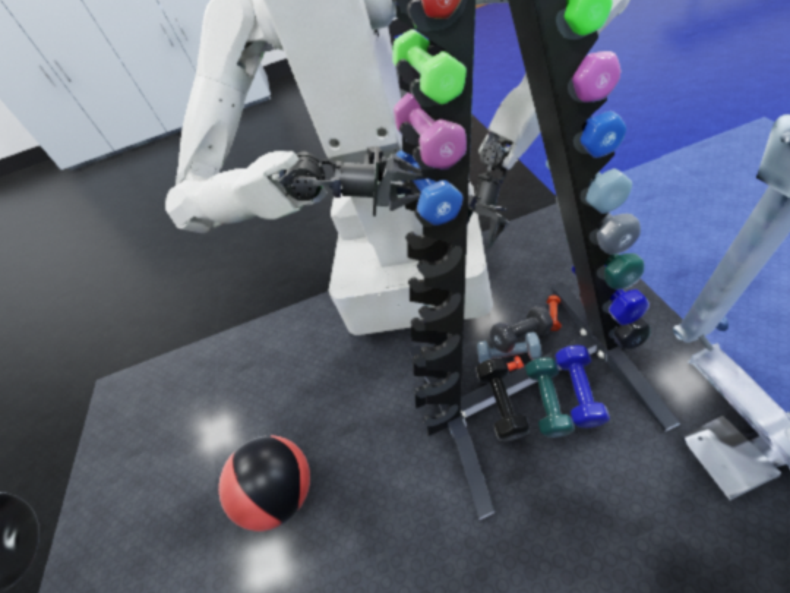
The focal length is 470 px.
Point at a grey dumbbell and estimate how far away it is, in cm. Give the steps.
Pixel: (499, 338)
Edges: (491, 343), (550, 315)
Size in pixels = sqrt((550 - 491)^2 + (343 - 315)^2) = 65 px
True size ≈ 20.2 cm
Distance from the camera = focal length * true size / size in pixels = 470 * 20.2 / 65 = 146.1 cm
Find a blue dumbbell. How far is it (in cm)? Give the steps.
Pixel: (436, 201)
Edges: (418, 203), (462, 197)
Size in pixels = sqrt((462 - 418)^2 + (203 - 197)^2) = 44 px
True size ≈ 7.2 cm
Distance from the camera = focal length * true size / size in pixels = 470 * 7.2 / 44 = 76.9 cm
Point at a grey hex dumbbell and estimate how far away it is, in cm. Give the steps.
Pixel: (609, 239)
Edges: (596, 233), (640, 233)
Size in pixels = 640 - 596 = 44 px
True size ≈ 8.7 cm
Distance from the camera = focal length * true size / size in pixels = 470 * 8.7 / 44 = 92.9 cm
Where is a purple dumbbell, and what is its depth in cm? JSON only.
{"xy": [435, 135], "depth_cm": 68.7}
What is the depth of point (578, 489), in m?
1.127
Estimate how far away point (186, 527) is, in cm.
129.0
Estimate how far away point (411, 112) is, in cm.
78.8
